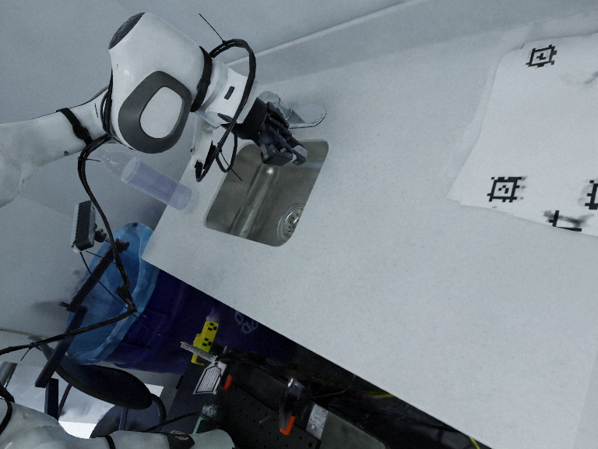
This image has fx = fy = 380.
Input: The water bottle @ column 128, row 174: more than 59 inches from the lens or not?
Output: Nope.
Input: What's the camera depth reading for the tap plate @ column 302, row 116, in inches? Reply in plain English.
Output: The tap plate @ column 302, row 116 is at a depth of 36.1 inches.
Input: How far back from the lens is the point at column 426, row 426, in inches? Reply in plain English.
Output: The point at column 426, row 426 has a depth from the camera of 50.3 inches.
Input: Order the point at column 71, row 65 and the point at column 8, row 239 by distance to the camera: which is closest? Reply in plain English.
Output: In the depth comparison of the point at column 71, row 65 and the point at column 8, row 239, the closer one is the point at column 71, row 65.
Input: I'd like to know the distance between the tap plate @ column 302, row 116 and the point at column 71, row 65. Answer in inches. Reply in plain English.
Output: The tap plate @ column 302, row 116 and the point at column 71, row 65 are 31.0 inches apart.
Input: What's the distance from my viewpoint to the point at column 559, row 237, in inches? Reply in plain English.
Output: In camera coordinates, the point at column 559, row 237 has a depth of 18.3 inches.
Input: How far does the camera sit from the point at column 16, row 291, in inches? Reply in plain English.
Output: From the viewpoint of this photo, the point at column 16, row 291 is 59.8 inches away.
